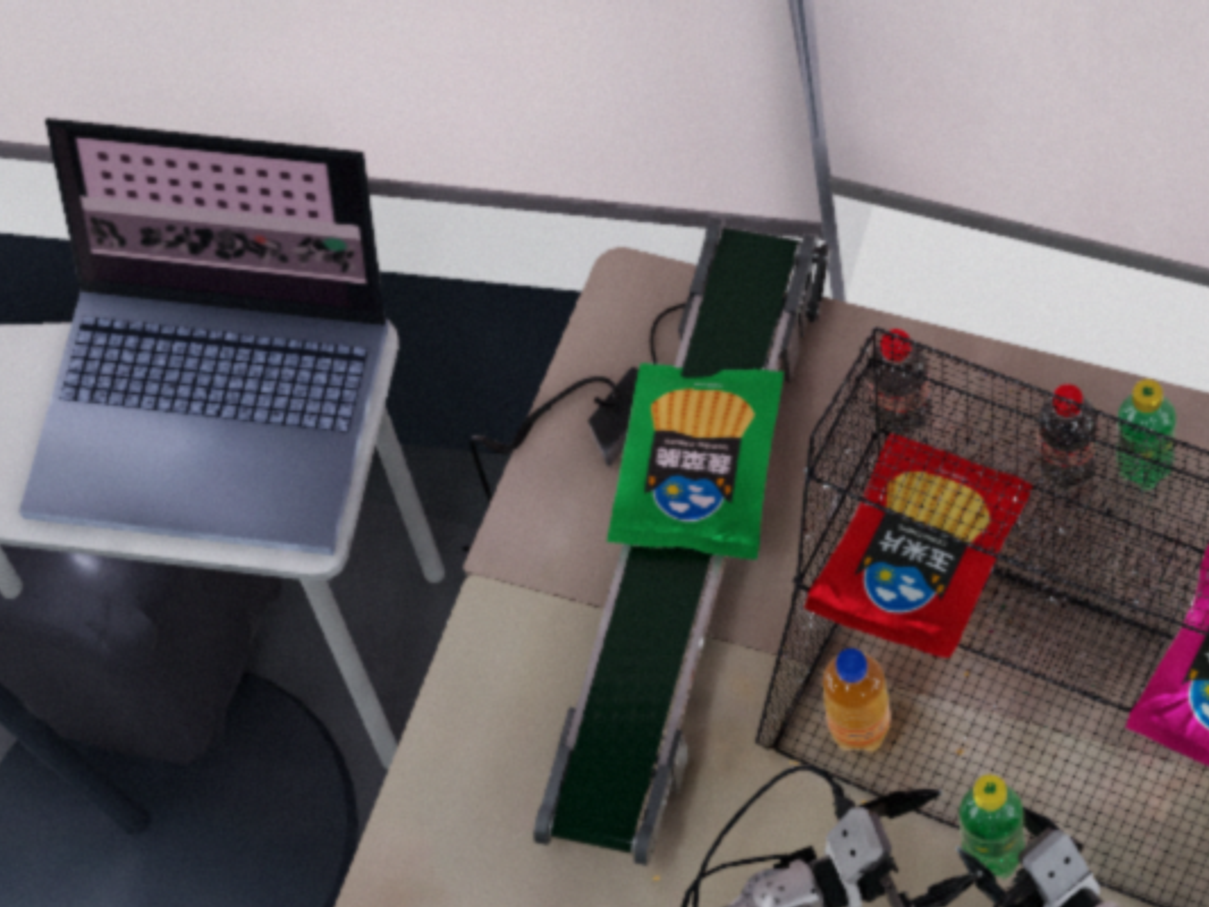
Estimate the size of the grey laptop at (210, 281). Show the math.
Actual size ≈ 43.1 cm
Edges: (184, 537), (226, 136)
Apparent size = √((226 − 184)² + (537 − 136)²) = 403 px
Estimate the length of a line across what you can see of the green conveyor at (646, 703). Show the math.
Actual size ≈ 10.3 cm
Edges: (583, 685), (682, 714)
Apparent size = √((682 − 583)² + (714 − 685)²) = 103 px
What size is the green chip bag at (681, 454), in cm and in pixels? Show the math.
Actual size ≈ 14.5 cm
Edges: (624, 446), (766, 466)
Apparent size = √((766 − 624)² + (466 − 446)²) = 143 px
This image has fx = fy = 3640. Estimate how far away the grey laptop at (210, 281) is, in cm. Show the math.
Depth = focal length × actual size / apparent size = 3640 × 43.1 / 403 = 389.3 cm
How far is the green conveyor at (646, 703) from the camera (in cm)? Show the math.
Depth = focal length × actual size / apparent size = 3640 × 10.3 / 103 = 364.0 cm
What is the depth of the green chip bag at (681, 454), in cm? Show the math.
Depth = focal length × actual size / apparent size = 3640 × 14.5 / 143 = 369.1 cm
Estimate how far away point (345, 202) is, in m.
3.89
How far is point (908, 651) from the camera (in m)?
3.63
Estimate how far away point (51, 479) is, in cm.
395.3
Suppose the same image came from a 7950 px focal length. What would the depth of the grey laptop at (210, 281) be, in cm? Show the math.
Depth = focal length × actual size / apparent size = 7950 × 43.1 / 403 = 850.2 cm
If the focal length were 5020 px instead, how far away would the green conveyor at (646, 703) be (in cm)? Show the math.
Depth = focal length × actual size / apparent size = 5020 × 10.3 / 103 = 502.0 cm
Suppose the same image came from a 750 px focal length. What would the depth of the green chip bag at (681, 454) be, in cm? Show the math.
Depth = focal length × actual size / apparent size = 750 × 14.5 / 143 = 76.0 cm
